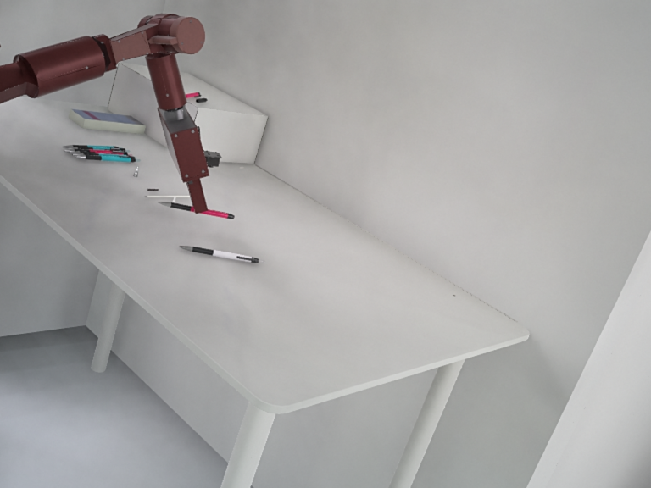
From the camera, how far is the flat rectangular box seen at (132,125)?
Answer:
About 1.80 meters.
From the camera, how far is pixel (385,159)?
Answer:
About 1.64 meters.
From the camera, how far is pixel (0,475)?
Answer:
About 1.72 meters.
